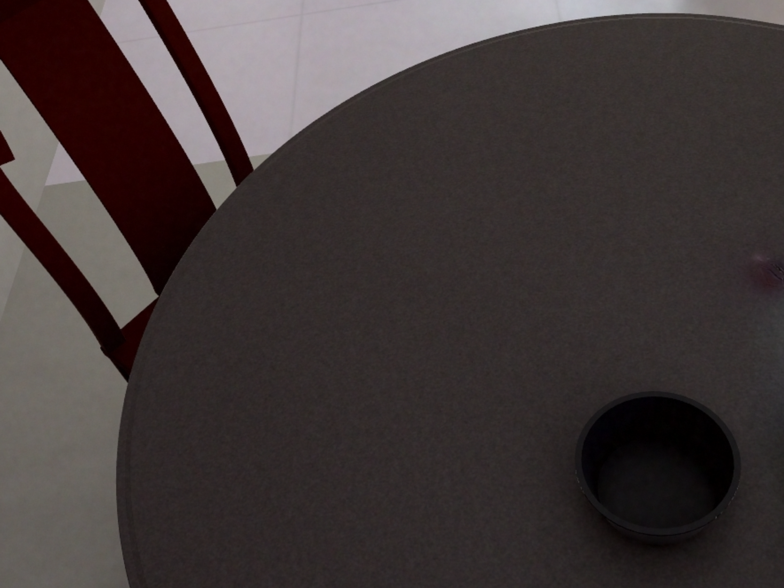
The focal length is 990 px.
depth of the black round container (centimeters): 111.3
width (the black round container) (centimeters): 17.0
